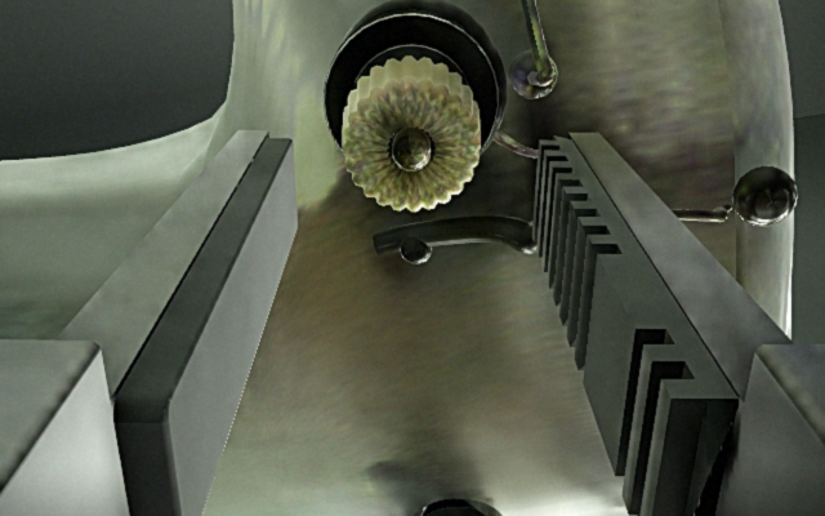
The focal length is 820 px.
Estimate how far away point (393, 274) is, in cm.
13.3
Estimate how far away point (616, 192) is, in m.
0.08
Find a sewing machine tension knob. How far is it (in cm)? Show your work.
Position in the image: (438, 99)
Opposite edges: (411, 55), (411, 211)
Apparent size = 211 − 55 = 156 px
Physical size ≈ 1.9 cm
Distance = focal length × physical size / apparent size = 820 × 1.9 / 156 = 10.0 cm
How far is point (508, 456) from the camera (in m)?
0.15
